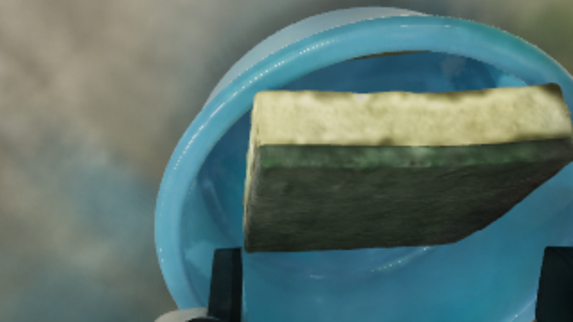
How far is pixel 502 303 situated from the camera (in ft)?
0.641

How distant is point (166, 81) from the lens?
18.4cm

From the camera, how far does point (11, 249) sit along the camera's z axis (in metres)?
0.162

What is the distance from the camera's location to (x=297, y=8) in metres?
0.175

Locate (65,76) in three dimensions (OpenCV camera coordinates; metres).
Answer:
(-0.066, -0.025, 0.180)

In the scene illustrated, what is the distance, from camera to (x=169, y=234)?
0.160 meters

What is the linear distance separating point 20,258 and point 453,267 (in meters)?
0.139

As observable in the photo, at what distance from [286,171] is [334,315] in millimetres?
96

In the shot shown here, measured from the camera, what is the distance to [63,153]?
18.8cm

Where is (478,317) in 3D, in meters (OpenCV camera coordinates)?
(0.059, 0.048, 0.199)

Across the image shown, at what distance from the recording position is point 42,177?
0.182 m

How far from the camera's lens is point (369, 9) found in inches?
6.71

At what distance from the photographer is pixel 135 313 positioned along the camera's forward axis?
0.620 feet

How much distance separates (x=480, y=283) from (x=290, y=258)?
0.063 meters

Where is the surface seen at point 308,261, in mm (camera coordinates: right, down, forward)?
(7, 36, 224)
